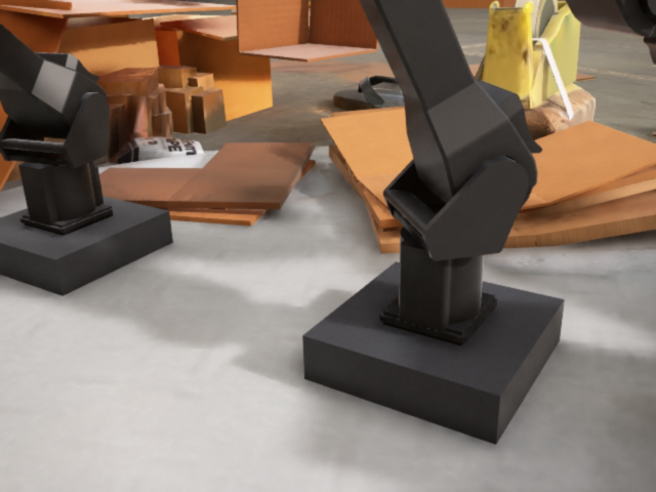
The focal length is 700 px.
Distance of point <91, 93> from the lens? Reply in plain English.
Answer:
Its depth is about 25.5 in.
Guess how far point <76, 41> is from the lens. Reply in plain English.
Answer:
Approximately 41.7 in.
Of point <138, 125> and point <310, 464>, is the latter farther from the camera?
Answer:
No
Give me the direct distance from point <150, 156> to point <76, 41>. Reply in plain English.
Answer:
8.6 in or so.
